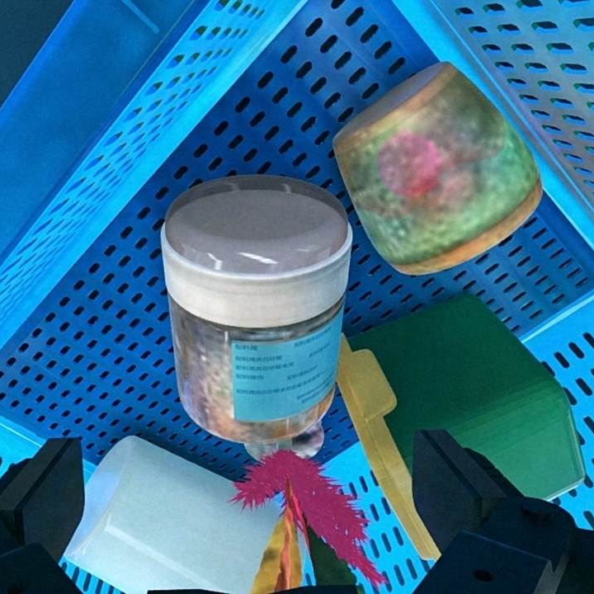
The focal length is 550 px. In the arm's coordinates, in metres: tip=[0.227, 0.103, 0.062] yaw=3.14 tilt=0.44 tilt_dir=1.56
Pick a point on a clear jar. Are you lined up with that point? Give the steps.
Clear jar: at (297, 388)
Spot straight below the gripper: (246, 355)
Offset right in the picture ≈ 0.018 m
Offset up in the picture ≈ -0.018 m
Picture right, in the arm's axes = (cos(yaw), sin(yaw)) = (cos(3.14), sin(3.14)) = (-1.000, 0.002)
Picture up, in the arm's axes = (-sin(yaw), cos(yaw)) = (-0.002, -1.000)
Move = offset right × picture right + offset up × picture up = 0.018 × (-1.000, 0.002) + (-0.018) × (-0.002, -1.000) = (-0.018, 0.018) m
Target = tip + move = (0.227, 0.103) + (-0.018, 0.018) = (0.209, 0.121) m
Length of the move = √((-0.018)² + 0.018²) = 0.025 m
Lined up (within 0.02 m)? 0.025 ≥ 0.02, so no
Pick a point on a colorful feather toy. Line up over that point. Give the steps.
Colorful feather toy: at (298, 481)
Spot straight below the gripper: (246, 355)
Offset right in the picture ≈ 0.022 m
Offset up in the picture ≈ -0.094 m
Picture right, in the arm's axes = (cos(yaw), sin(yaw)) = (cos(3.14), sin(3.14)) = (-1.000, 0.002)
Picture up, in the arm's axes = (-sin(yaw), cos(yaw)) = (-0.002, -1.000)
Move = offset right × picture right + offset up × picture up = 0.022 × (-1.000, 0.002) + (-0.094) × (-0.002, -1.000) = (-0.022, 0.094) m
Target = tip + move = (0.227, 0.103) + (-0.022, 0.094) = (0.205, 0.197) m
Length of the move = √((-0.022)² + 0.094²) = 0.097 m
Lined up before moving (within 0.02 m)? 0.097 ≥ 0.02, so no
